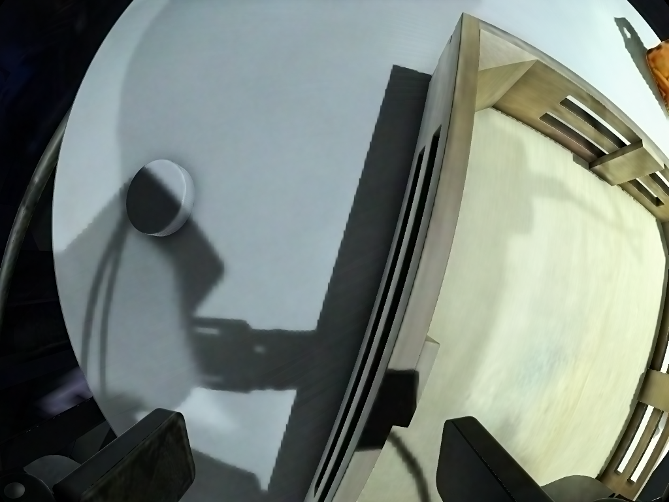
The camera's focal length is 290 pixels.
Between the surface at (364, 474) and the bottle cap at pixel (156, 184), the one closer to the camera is the surface at (364, 474).
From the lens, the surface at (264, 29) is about one hundred forty-two millimetres away.
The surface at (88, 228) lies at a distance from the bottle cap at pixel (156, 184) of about seventy millimetres.
